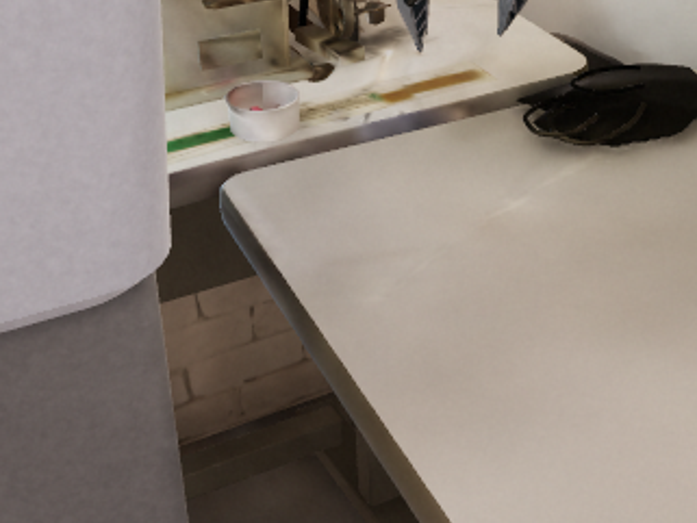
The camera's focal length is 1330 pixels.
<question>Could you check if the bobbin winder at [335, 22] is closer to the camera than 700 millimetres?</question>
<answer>no</answer>
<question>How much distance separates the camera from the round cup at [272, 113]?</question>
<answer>~1104 millimetres</answer>
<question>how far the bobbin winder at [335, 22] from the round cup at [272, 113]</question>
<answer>~199 millimetres</answer>
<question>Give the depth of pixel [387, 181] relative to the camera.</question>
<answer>~1079 millimetres</answer>
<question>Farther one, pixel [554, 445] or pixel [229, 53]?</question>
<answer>pixel [229, 53]</answer>
